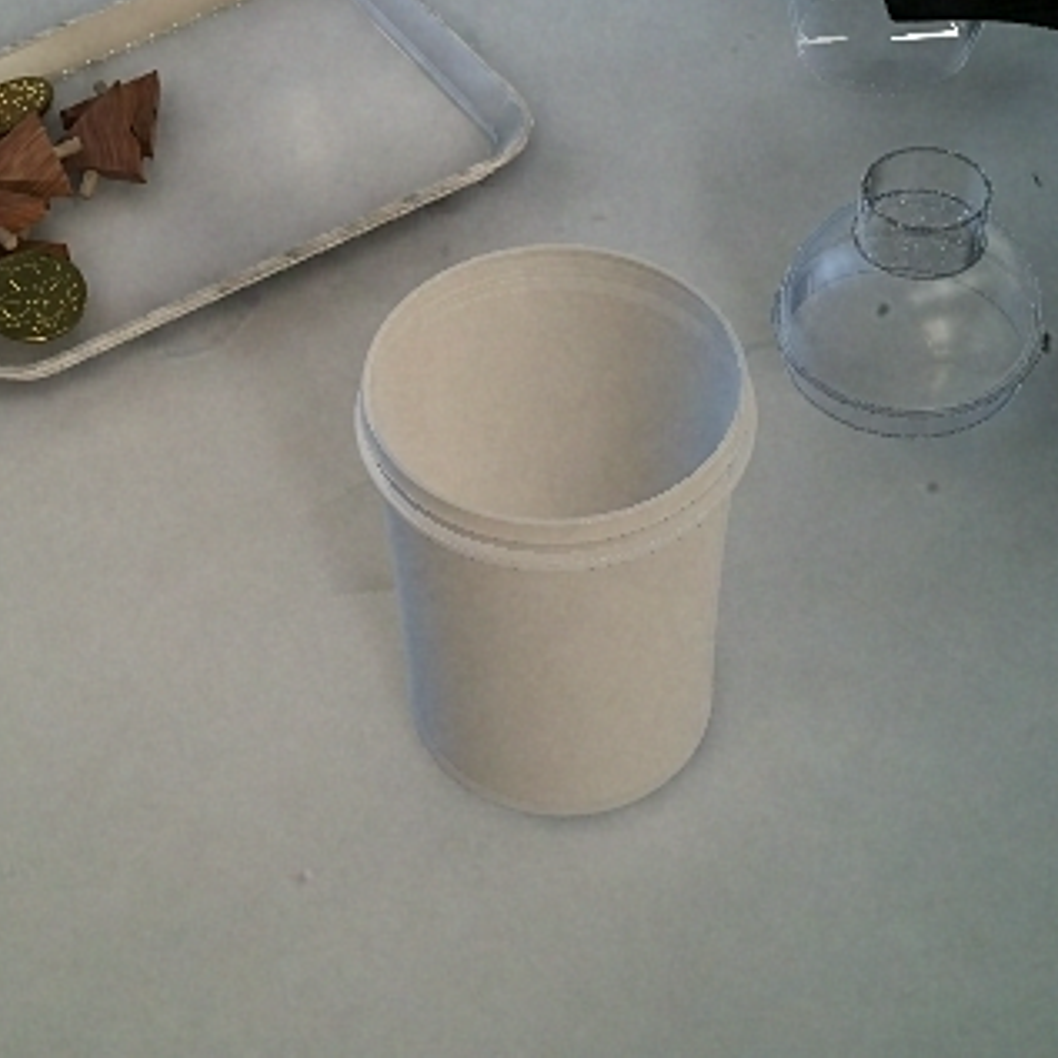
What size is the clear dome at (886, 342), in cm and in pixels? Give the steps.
Actual span ≈ 8.2 cm
Opposite edges: (823, 413), (997, 219)
Span in the image = √((997 − 823)² + (413 − 219)²) = 261 px
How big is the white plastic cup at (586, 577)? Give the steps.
Actual span ≈ 16.3 cm
Opposite edges: (521, 247), (631, 800)
Span in the image = √((631 − 521)² + (800 − 247)²) = 564 px
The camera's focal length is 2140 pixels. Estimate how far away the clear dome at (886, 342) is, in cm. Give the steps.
Depth = focal length × actual span ÷ span in the image = 2140 × 8.2 ÷ 261 = 67.2 cm
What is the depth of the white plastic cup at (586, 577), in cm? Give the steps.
Depth = focal length × actual span ÷ span in the image = 2140 × 16.3 ÷ 564 = 61.8 cm
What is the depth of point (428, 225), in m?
0.80
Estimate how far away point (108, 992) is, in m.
0.60
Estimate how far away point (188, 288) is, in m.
0.78
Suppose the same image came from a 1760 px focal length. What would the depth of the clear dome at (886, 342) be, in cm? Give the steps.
Depth = focal length × actual span ÷ span in the image = 1760 × 8.2 ÷ 261 = 55.3 cm
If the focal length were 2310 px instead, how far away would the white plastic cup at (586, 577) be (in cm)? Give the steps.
Depth = focal length × actual span ÷ span in the image = 2310 × 16.3 ÷ 564 = 66.8 cm
